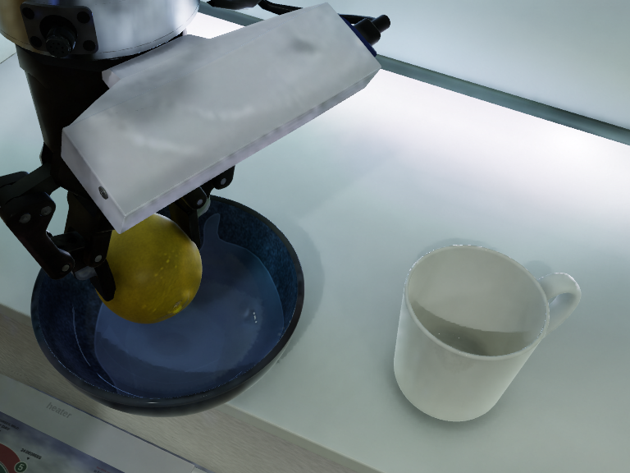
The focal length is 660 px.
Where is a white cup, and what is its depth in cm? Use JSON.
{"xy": [492, 324], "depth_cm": 48.2}
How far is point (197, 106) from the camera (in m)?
0.24
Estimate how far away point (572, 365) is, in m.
0.51
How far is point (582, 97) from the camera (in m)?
0.63
